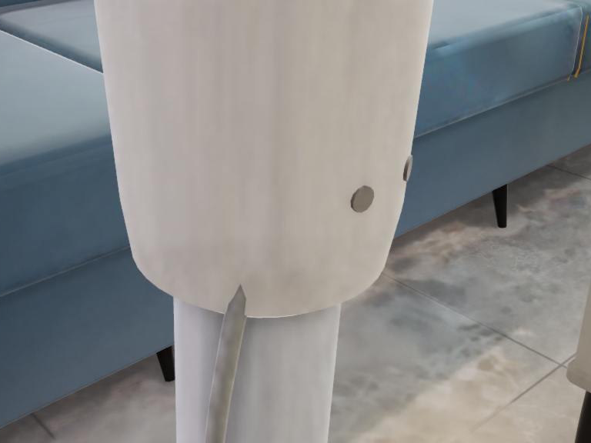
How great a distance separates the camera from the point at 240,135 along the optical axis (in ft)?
0.44

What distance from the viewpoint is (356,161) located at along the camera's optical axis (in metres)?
0.14

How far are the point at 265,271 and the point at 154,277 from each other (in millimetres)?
26

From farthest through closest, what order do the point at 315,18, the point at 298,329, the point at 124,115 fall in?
the point at 298,329 > the point at 124,115 > the point at 315,18

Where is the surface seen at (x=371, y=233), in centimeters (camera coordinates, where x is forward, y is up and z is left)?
(15.5, -0.2, -1.4)

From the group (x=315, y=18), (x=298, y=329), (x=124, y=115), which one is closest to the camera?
(x=315, y=18)

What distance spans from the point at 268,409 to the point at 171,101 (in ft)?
0.25

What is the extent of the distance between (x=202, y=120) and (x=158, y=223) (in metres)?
0.03

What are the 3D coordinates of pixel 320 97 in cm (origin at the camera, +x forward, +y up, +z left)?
(13.3, 2.0, -0.4)

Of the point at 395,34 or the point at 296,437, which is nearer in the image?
the point at 395,34

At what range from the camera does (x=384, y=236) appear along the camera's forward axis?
0.525ft

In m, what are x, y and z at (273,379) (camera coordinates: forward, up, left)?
(0.175, -0.034, 0.005)

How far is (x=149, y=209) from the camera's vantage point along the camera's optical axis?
0.495 ft

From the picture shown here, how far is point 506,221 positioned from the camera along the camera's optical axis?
1510 millimetres

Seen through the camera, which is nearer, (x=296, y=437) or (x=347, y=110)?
(x=347, y=110)

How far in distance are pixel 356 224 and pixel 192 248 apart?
3.0cm

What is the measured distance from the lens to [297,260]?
148 millimetres

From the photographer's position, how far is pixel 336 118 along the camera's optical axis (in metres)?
0.14

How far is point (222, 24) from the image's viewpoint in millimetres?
126

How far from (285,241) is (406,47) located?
40mm

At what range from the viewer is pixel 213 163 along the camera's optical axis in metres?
0.14
